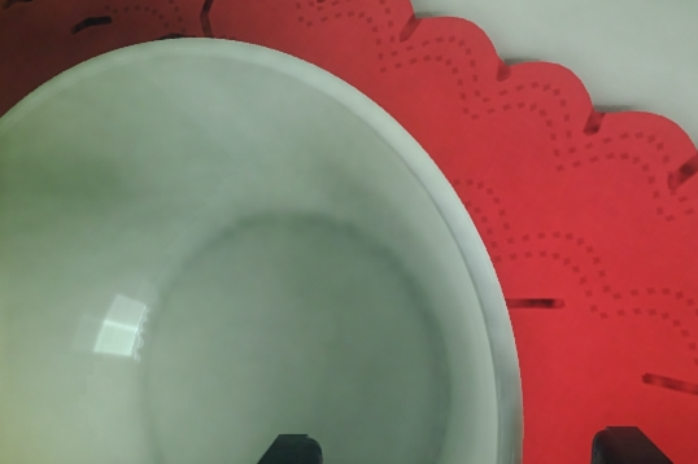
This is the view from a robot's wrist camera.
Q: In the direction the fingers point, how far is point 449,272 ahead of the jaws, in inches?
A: 2.1 inches.
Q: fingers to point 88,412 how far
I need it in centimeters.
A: 11.4 centimeters.
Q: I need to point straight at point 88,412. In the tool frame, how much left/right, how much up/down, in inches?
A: Left: 3.2 inches; down: 1.3 inches.
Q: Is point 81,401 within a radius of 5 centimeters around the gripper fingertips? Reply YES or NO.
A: NO.
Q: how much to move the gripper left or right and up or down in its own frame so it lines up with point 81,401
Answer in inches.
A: Left: 3.2 inches; down: 1.2 inches.
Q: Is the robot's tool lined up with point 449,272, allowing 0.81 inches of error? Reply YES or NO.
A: YES.
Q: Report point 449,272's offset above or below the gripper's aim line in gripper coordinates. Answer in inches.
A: Up: 0.4 inches.
